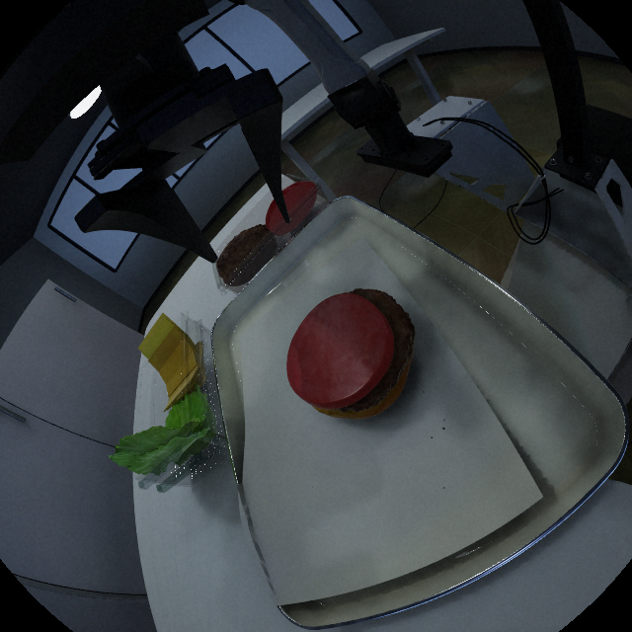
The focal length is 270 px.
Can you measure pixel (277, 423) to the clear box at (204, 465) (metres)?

About 0.106 meters

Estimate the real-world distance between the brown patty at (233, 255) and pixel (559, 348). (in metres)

About 0.329 meters

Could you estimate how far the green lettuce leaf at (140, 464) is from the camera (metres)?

About 0.208 meters

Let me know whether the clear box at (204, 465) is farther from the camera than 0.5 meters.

Nope

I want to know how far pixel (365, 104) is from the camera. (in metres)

About 0.293 meters

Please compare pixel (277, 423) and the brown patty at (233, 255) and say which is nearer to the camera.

Pixel (277, 423)

